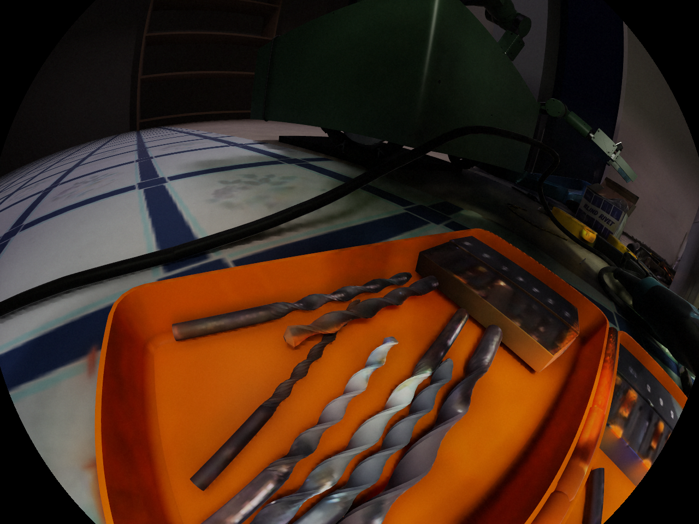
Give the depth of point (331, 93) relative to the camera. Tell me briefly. Point (331, 93) sits about 28.3 cm away.
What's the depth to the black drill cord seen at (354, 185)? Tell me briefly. Its depth is about 15.1 cm.
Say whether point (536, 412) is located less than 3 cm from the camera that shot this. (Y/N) N
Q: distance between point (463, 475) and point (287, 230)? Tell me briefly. Around 15.4 cm.
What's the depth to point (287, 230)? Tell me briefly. 15.8 cm or so.
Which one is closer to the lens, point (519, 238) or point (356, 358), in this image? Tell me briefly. That would be point (356, 358).
